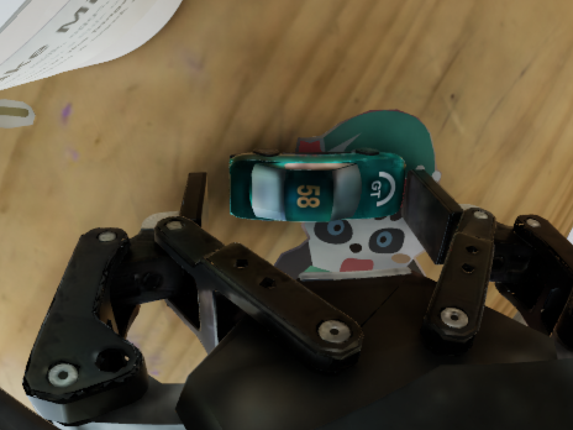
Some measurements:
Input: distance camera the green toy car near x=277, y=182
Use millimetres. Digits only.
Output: 146
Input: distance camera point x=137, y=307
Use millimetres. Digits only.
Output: 116
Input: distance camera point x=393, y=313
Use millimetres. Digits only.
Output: 90
